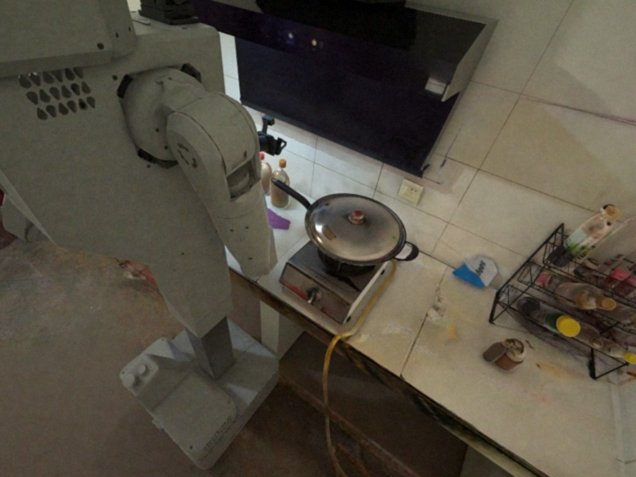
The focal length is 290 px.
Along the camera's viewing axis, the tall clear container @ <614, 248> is 864 mm out.
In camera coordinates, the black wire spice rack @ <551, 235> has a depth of 996 mm.
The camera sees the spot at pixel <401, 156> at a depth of 1068 mm.
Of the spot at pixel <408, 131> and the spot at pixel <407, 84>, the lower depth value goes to the spot at pixel <407, 84>.
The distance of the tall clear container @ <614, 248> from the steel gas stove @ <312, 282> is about 904 mm.
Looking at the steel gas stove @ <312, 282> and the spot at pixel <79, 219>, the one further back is the steel gas stove @ <312, 282>.
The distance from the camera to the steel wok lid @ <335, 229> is 996 mm.
